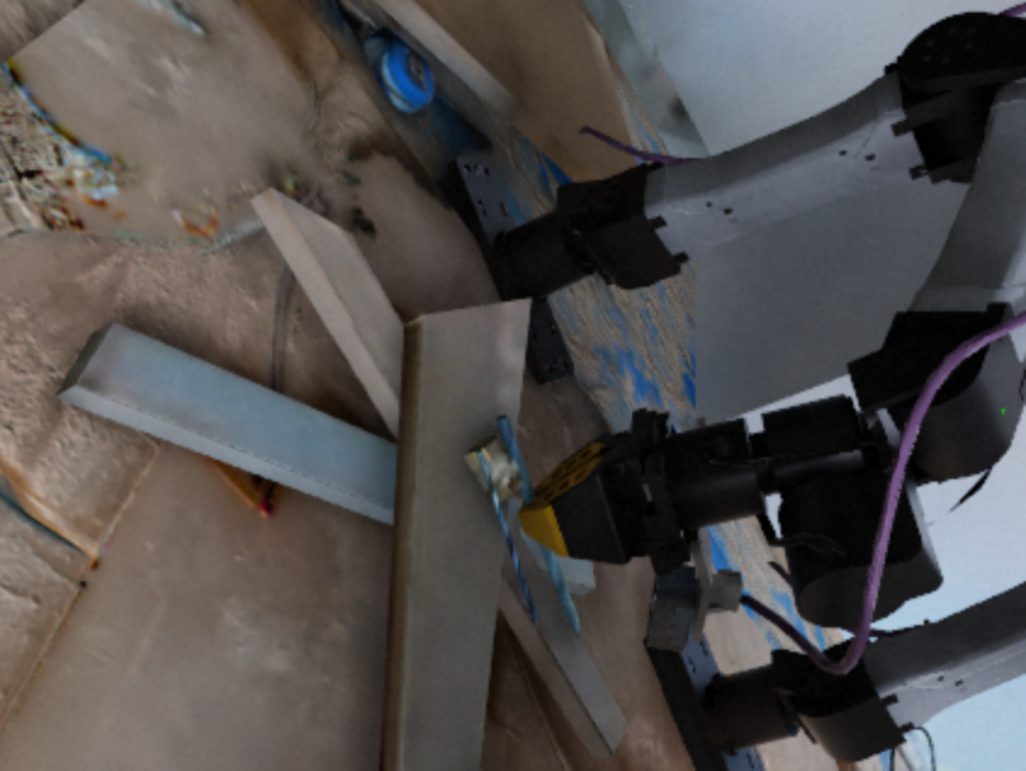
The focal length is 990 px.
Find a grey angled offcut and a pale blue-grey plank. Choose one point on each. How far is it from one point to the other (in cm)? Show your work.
Grey angled offcut: at (451, 653), depth ≈ 51.8 cm
Pale blue-grey plank: at (183, 407), depth ≈ 44.5 cm
Difference in the image plane ≈ 16.7 cm
Depth difference = 51.8 - 44.5 = 7.3 cm
Distance = sqrt(difference in the image plane^2 + depth difference^2) = sqrt(16.7^2 + 7.3^2) = 18.2 cm
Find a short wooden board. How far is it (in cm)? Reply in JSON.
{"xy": [312, 249], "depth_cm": 54.4}
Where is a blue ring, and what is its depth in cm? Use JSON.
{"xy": [412, 69], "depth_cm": 80.1}
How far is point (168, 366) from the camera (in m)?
0.45
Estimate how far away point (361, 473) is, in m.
0.54
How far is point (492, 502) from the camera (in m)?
0.57
